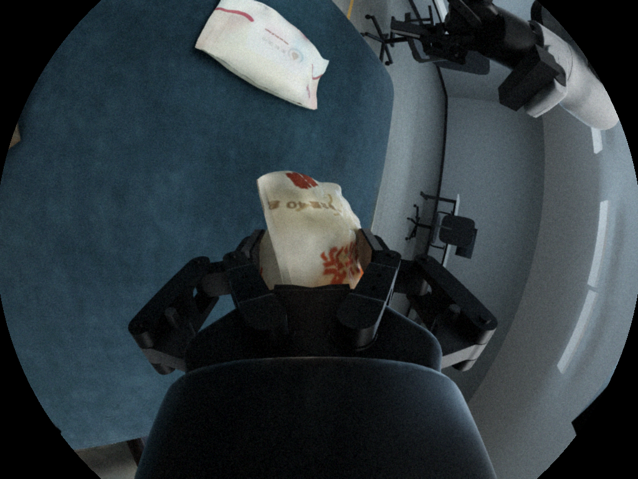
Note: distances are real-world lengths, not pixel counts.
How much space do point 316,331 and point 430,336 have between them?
3.7 cm

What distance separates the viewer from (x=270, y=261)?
12.1 cm

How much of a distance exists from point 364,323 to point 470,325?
43 mm

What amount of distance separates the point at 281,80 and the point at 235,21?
3.40 inches

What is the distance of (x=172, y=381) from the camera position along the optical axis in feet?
0.634

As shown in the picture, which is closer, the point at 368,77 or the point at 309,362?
the point at 309,362

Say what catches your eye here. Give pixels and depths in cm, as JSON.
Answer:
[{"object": "white wet wipes pack", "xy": [266, 50], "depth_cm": 16.7}]

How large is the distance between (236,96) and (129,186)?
0.138 m

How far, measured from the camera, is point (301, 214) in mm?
114

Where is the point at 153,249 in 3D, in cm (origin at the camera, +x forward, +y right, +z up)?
(16.5, -15.1, -0.9)

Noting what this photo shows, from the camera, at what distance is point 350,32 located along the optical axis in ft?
0.946

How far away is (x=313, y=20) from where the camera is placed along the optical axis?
221 mm

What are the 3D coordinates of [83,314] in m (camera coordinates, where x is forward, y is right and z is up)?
(0.110, -0.210, -0.066)

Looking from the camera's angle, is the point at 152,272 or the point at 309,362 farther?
the point at 152,272

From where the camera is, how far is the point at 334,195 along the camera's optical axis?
0.459 feet

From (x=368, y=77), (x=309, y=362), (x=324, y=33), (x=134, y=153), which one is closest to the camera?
(x=309, y=362)

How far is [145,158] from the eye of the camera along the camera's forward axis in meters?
0.140

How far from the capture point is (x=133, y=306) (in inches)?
6.03
